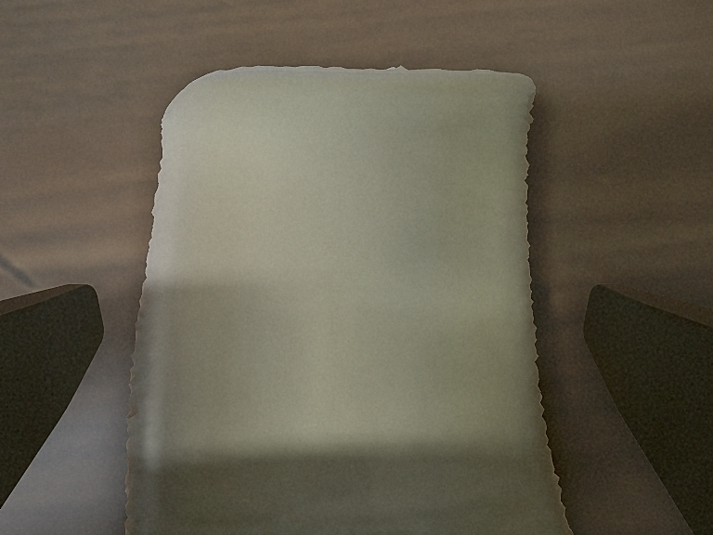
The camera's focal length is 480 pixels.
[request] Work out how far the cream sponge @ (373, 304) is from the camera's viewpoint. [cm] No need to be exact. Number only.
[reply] 9
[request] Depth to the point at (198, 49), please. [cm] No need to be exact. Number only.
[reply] 11
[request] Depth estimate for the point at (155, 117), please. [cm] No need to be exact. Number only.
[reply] 11
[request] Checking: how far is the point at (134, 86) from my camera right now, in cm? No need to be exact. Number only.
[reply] 11
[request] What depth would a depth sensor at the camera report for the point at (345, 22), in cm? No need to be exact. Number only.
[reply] 12
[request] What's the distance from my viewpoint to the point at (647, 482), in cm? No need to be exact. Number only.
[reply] 10
